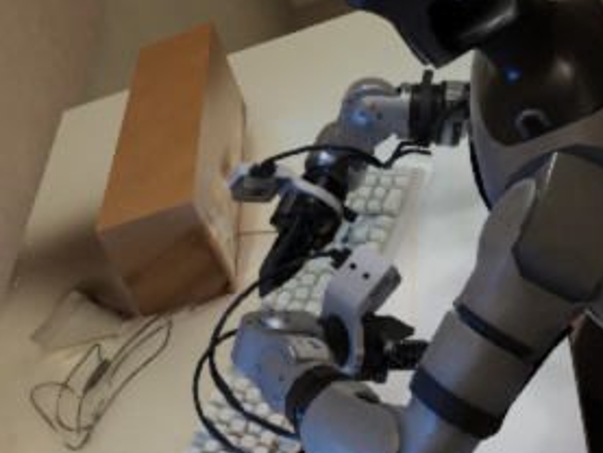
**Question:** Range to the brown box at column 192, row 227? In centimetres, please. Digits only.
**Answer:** 121.7

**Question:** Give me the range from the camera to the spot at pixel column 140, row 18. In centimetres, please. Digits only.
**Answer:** 215.4

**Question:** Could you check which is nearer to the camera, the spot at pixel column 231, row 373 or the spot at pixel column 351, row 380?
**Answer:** spot at pixel column 351, row 380

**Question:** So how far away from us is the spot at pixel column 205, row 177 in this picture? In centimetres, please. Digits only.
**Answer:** 126.1

